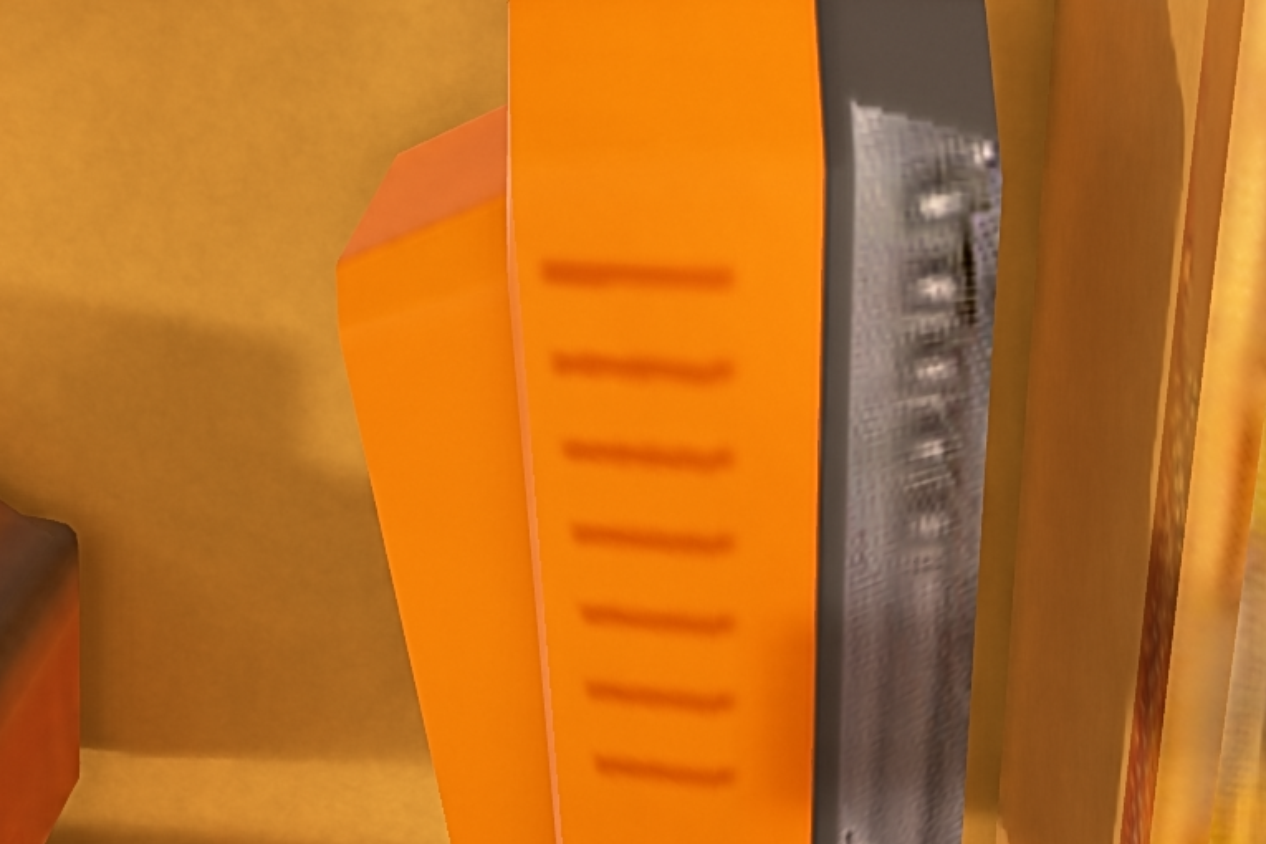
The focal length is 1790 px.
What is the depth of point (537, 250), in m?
0.18
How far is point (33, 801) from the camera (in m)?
0.27
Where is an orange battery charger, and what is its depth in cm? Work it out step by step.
Pixel: (737, 363)
Edge pixels: (382, 529), (981, 529)
Size in the image = 981 - 382 = 599 px
True size ≈ 6.6 cm
Depth = focal length × true size / size in the image = 1790 × 6.6 / 599 = 19.7 cm
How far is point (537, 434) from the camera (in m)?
0.19
